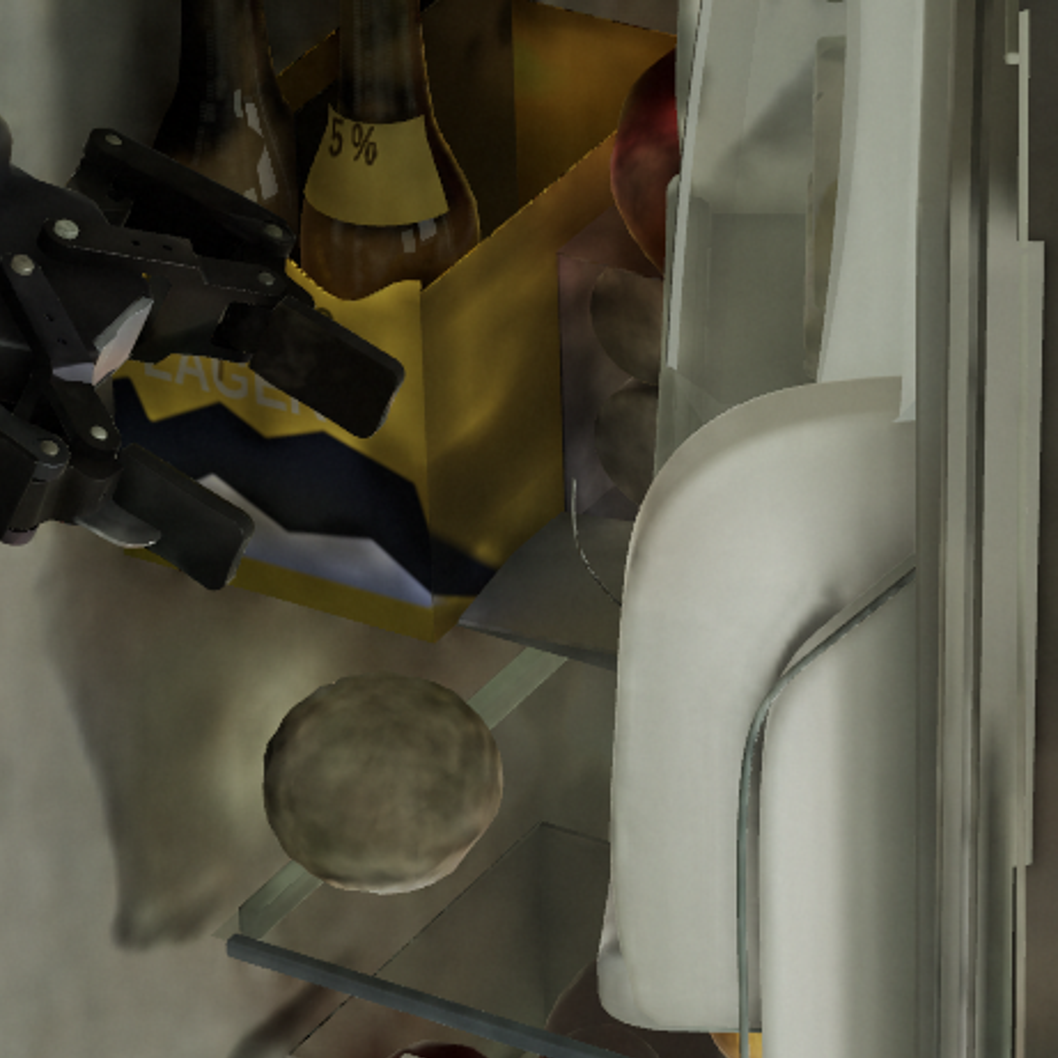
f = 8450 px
The round food measures 0.08 metres across.
The z-distance from the camera to the round food is 2.93 metres.
